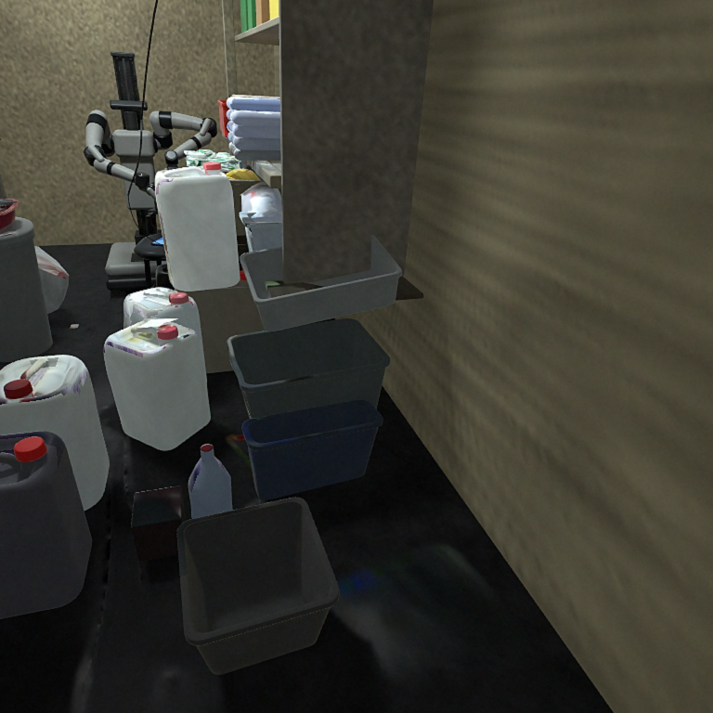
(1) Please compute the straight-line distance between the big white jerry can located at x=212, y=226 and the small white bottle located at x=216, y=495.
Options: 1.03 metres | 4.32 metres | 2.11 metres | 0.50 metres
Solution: 1.03 metres
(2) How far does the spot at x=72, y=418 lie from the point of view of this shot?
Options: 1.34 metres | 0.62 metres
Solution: 1.34 metres
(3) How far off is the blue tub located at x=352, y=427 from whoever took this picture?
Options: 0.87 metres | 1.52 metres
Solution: 1.52 metres
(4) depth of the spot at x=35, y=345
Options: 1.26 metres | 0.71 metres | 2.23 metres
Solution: 2.23 metres
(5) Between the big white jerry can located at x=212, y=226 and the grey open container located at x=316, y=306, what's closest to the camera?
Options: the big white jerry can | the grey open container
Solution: the grey open container
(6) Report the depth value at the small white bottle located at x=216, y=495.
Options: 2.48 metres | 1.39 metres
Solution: 1.39 metres
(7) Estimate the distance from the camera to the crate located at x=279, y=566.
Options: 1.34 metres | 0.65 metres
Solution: 1.34 metres
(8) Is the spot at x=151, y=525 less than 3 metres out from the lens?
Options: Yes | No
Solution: Yes
